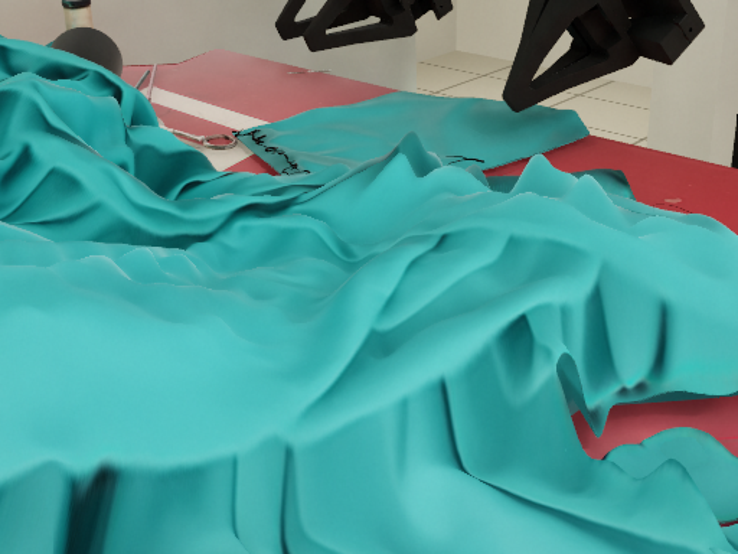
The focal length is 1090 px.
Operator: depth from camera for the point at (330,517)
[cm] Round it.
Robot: 31
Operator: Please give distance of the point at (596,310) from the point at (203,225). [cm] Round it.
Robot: 18
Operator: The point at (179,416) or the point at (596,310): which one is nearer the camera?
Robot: point at (179,416)
